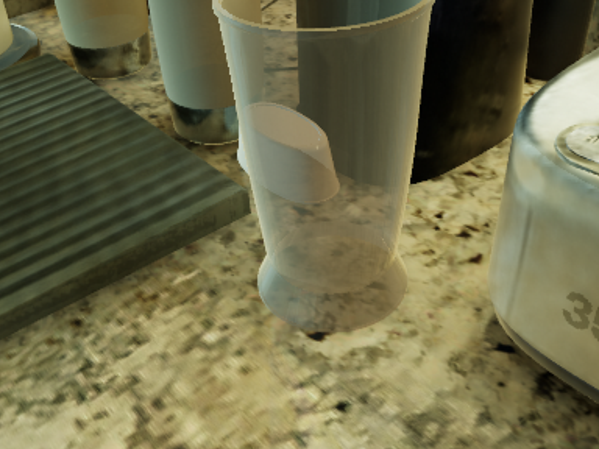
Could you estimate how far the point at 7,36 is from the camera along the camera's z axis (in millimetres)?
718

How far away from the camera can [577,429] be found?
1.212 ft

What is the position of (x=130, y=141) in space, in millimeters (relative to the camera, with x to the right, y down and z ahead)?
(-128, -63, 564)

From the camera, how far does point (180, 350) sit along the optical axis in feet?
1.373

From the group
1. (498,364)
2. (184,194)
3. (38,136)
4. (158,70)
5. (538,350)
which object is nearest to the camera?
(538,350)

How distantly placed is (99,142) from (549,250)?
0.352 m

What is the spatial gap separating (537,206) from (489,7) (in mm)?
204

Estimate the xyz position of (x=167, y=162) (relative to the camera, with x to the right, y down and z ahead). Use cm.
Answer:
(-9.4, -4.4, 53.5)

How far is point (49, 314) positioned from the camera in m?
0.443

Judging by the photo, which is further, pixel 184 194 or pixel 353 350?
pixel 184 194

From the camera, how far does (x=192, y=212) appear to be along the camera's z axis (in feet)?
1.600

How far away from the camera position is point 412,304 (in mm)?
440

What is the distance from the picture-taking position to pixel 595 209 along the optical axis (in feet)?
1.027

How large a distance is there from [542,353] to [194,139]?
1.054 ft

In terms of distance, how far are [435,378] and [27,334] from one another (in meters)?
0.232

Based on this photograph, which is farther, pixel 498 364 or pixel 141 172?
pixel 141 172

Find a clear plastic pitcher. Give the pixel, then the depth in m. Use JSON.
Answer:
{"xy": [336, 173], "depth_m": 0.359}

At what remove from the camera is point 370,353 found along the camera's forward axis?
1.351ft

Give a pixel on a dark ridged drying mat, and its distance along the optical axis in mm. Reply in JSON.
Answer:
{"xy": [78, 190], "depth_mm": 515}
